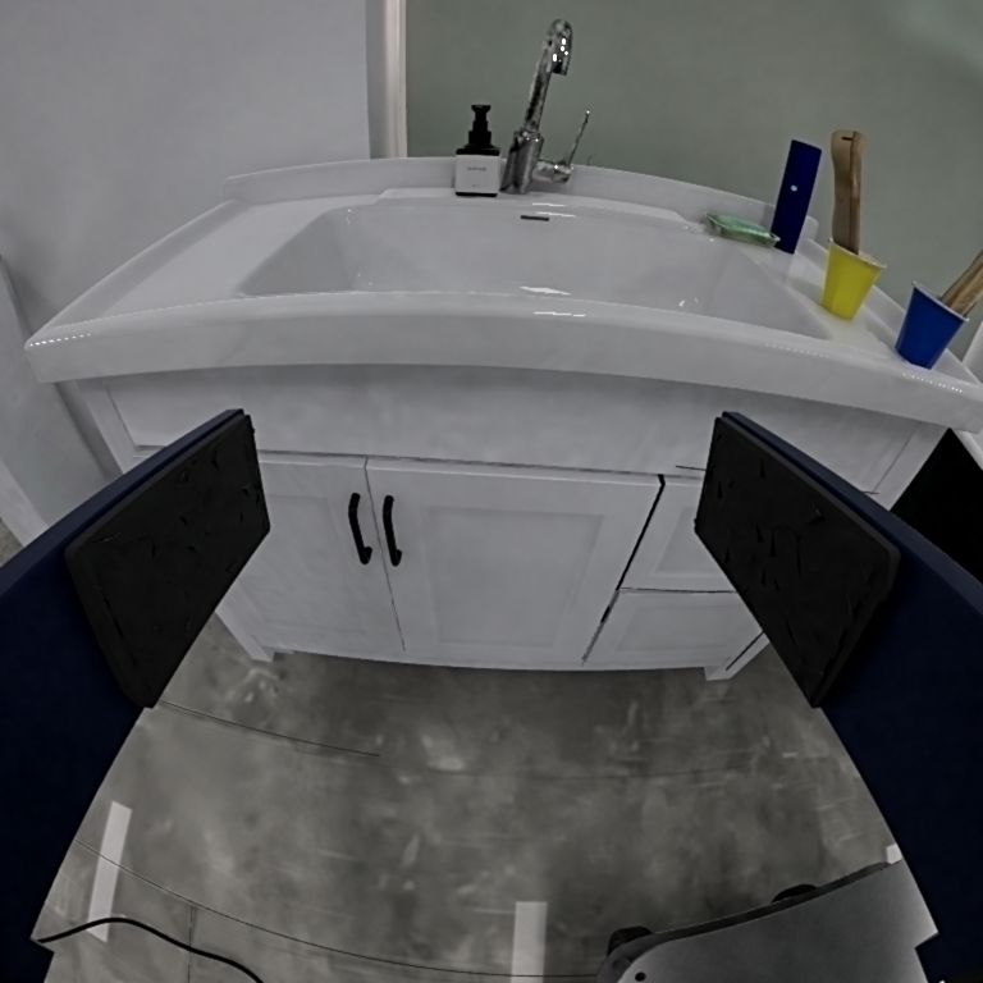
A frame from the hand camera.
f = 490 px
How far is the spot at (x=306, y=487) displaced sideways from the gripper fingers? (Unit: m)

0.181 left

Need the left-right offset of the spot at (x=645, y=475) wrt the fingertips. (Unit: m)

0.160 right

How far off is the spot at (x=574, y=522) from the hand's fingertips? (Unit: m)

0.427

fingertips to the spot at (x=306, y=487), forward component along the gripper's axis only? (Unit: m)

0.347

